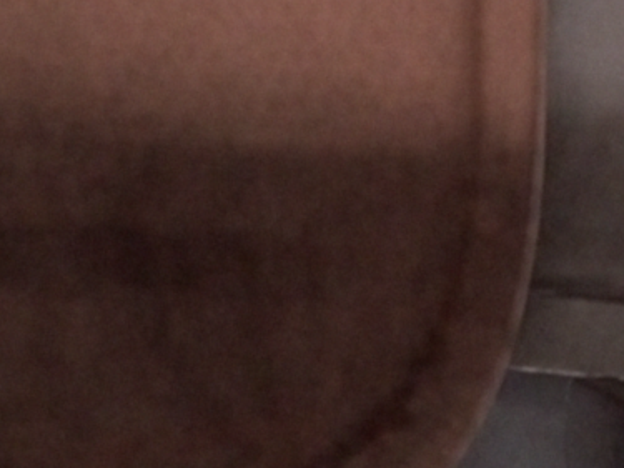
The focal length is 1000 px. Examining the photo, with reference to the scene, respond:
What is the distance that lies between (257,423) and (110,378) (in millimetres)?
15

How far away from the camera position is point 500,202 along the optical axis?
102 mm

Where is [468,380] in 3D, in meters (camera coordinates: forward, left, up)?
(0.101, -0.015, -0.014)

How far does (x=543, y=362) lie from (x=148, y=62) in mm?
61

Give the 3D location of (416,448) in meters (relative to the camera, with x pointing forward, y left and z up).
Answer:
(0.100, -0.010, -0.021)

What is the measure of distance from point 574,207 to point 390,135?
0.037 meters

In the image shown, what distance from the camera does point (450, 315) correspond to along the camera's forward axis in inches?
4.01

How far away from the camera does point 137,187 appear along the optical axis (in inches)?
3.99

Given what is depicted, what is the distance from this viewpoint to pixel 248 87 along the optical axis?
103 millimetres

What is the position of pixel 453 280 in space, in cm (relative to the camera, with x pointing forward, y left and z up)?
(10.3, -1.4, -0.5)

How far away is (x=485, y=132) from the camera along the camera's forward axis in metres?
0.103

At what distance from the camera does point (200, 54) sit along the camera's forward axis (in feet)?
0.337

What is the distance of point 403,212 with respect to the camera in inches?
4.12

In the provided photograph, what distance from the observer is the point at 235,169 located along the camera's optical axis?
10.3cm

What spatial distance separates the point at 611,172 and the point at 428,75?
1.49 inches

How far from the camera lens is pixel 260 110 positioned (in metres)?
0.103
